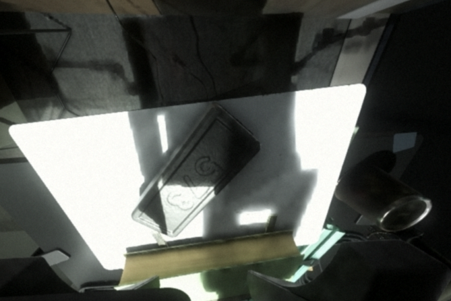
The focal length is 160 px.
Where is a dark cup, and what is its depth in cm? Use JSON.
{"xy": [377, 203], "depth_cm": 19.9}
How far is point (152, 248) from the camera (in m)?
0.213
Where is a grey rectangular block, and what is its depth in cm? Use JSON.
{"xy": [175, 200], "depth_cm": 14.4}
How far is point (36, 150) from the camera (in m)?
0.143
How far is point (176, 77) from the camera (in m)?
0.983
